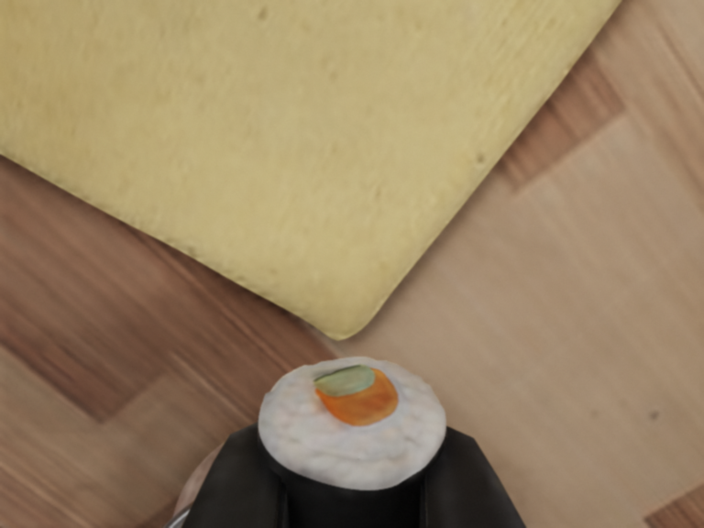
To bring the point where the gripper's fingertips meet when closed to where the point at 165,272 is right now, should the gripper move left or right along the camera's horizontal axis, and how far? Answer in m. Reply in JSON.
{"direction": "left", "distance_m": 0.045}

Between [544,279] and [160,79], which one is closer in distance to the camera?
[160,79]

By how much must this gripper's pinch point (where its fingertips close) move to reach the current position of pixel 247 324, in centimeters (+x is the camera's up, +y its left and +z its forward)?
(2.4, 2.6, 4.0)

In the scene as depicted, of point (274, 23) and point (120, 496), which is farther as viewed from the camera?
point (120, 496)

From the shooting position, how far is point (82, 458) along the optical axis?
0.198 m

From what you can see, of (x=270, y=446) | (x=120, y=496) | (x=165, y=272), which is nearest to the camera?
(x=270, y=446)

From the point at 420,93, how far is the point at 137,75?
5.7 cm

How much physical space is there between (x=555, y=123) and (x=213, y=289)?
89 millimetres

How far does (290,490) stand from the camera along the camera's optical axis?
0.122 meters

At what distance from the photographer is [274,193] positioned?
0.515 feet

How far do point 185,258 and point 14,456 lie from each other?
0.078 metres

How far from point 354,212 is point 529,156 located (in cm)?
4.2

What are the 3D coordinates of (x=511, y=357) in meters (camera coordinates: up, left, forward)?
(-0.024, -0.041, 0.188)

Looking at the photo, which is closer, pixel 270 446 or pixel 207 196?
pixel 270 446

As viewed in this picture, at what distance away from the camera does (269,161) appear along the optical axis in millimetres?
154

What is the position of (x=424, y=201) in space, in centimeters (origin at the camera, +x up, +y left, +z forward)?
(1.4, -1.6, 15.9)

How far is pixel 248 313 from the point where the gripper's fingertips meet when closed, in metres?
0.054

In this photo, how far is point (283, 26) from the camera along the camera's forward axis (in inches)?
5.59

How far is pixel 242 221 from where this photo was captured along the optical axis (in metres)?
0.159

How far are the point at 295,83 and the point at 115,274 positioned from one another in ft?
0.215

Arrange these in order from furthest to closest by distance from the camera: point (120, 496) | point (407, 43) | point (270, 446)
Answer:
point (120, 496) → point (407, 43) → point (270, 446)

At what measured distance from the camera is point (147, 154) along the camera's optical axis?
0.152 m

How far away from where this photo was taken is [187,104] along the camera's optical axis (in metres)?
0.148

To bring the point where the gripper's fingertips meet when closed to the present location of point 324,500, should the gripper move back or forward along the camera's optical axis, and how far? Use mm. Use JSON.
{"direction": "back", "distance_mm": 20}

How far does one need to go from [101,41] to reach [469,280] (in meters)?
0.098

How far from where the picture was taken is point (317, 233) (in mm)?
161

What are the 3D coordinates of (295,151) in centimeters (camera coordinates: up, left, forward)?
(2.4, 1.2, 15.3)
